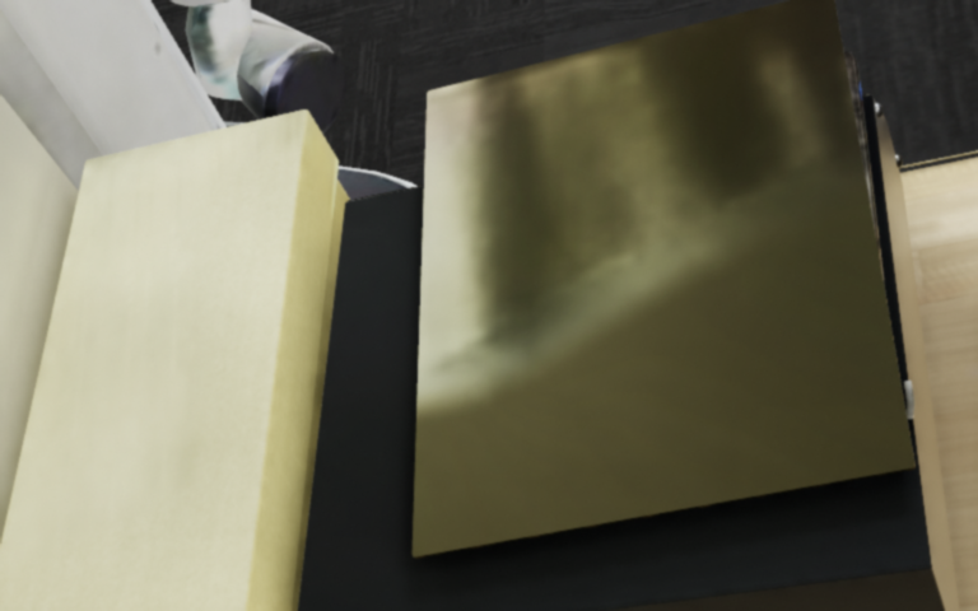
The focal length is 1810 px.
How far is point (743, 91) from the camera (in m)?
1.001
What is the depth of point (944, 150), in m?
2.265
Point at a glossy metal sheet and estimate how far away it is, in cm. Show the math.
Position in the image: (572, 271)
Edges: (420, 312), (874, 231)
Span in the image = √((874 − 420)² + (312 − 231)²) = 461 px
Physical span ≈ 24.5 cm
Distance = focal length × physical span ÷ span in the image = 1810 × 24.5 ÷ 461 = 96.2 cm
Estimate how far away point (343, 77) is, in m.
1.877
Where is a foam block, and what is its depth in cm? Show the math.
Position in the image: (196, 297)
Edges: (44, 348), (315, 377)
Span in the image = √((315 − 44)² + (377 − 348)²) = 273 px
Physical span ≈ 16.9 cm
Distance = focal length × physical span ÷ span in the image = 1810 × 16.9 ÷ 273 = 112.0 cm
